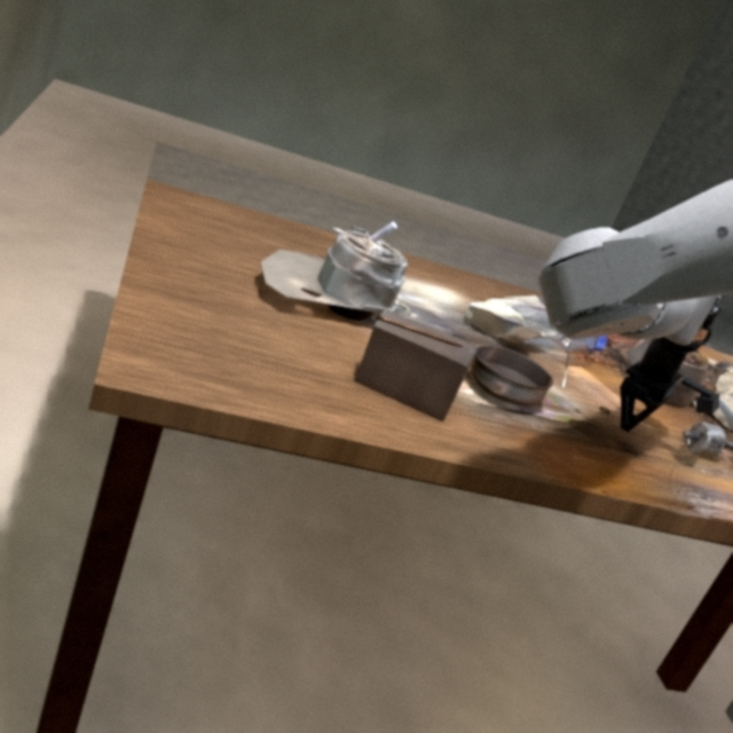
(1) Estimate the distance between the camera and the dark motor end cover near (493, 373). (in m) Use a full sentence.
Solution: The dark motor end cover near (493, 373) has a depth from the camera of 1.31 m.
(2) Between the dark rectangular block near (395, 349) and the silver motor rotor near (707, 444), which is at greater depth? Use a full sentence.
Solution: Of the dark rectangular block near (395, 349) and the silver motor rotor near (707, 444), the one with the larger depth is the silver motor rotor.
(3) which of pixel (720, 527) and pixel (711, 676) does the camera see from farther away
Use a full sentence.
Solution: Seen from the camera, of pixel (720, 527) and pixel (711, 676) the further one is pixel (711, 676).
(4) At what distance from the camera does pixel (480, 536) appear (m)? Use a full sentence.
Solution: In camera coordinates, pixel (480, 536) has a depth of 2.45 m.
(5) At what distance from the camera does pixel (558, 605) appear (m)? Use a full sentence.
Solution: Measured from the camera, pixel (558, 605) is 2.28 m away.
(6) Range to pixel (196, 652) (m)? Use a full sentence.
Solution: Looking through the camera, pixel (196, 652) is about 1.72 m away.
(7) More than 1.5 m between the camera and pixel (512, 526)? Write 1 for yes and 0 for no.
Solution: 1
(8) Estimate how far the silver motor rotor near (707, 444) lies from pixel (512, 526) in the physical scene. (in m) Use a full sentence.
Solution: Pixel (512, 526) and the silver motor rotor near (707, 444) are 1.21 m apart.
